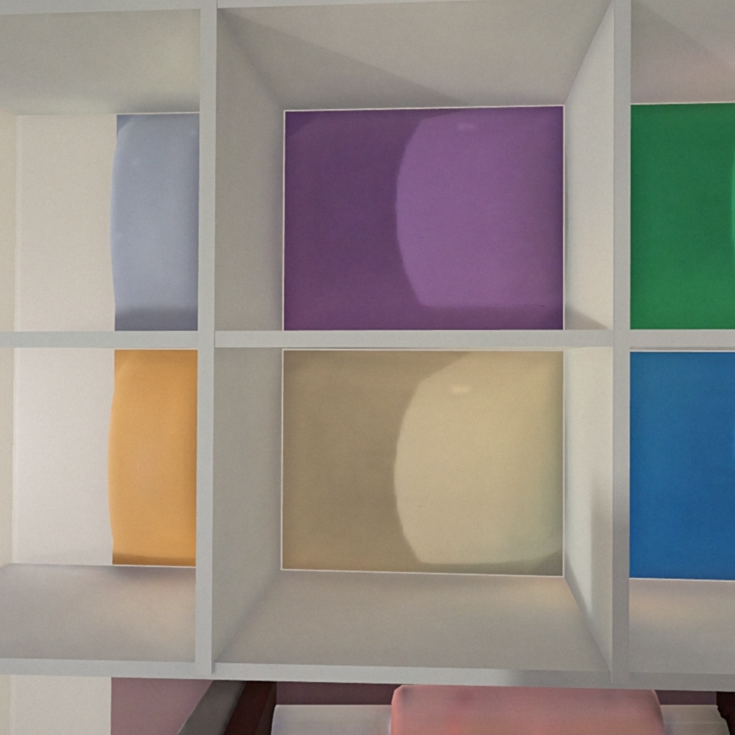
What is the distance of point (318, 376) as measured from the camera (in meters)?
0.09

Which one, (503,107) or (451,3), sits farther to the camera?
(503,107)

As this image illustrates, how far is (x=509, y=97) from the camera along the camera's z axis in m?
0.09

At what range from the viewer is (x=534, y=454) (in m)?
0.09

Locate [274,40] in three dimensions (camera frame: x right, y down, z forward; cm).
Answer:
(-1.0, -3.5, 7.4)

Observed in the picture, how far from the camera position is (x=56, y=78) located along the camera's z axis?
3.38 inches

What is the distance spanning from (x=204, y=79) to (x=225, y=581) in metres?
0.05

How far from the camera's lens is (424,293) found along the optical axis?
0.284 feet

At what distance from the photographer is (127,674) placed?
0.230 ft

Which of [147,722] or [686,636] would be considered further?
[147,722]

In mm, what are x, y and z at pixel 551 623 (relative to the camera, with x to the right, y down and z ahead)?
(20, 28, 78)

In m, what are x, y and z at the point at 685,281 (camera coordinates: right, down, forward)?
(0.039, -0.011, 0.083)

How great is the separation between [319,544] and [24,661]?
1.35 inches

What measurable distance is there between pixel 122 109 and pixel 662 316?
7.8cm

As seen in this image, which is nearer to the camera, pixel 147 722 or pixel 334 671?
pixel 334 671

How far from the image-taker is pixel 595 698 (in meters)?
0.08

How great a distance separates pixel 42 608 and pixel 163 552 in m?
0.01

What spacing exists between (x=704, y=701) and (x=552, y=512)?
0.091 ft

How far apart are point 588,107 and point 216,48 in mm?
40

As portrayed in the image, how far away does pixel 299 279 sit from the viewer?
0.302 ft

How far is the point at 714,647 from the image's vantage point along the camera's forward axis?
0.234 feet
